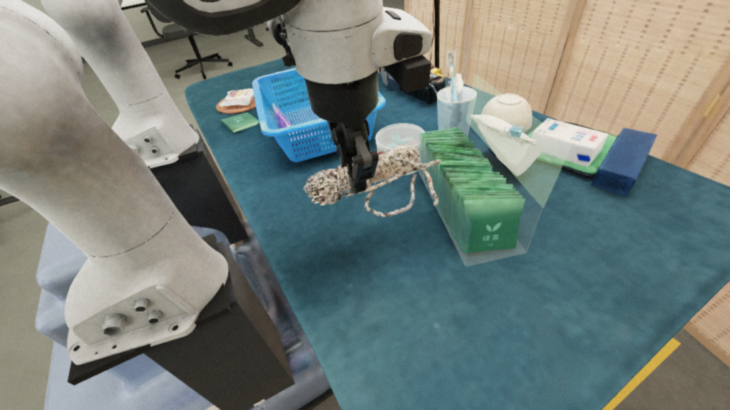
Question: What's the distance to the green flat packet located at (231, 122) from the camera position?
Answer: 896 mm.

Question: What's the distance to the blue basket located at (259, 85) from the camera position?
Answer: 833 mm.

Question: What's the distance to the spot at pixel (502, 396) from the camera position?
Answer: 351 mm.

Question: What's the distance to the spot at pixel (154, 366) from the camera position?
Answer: 749 mm.

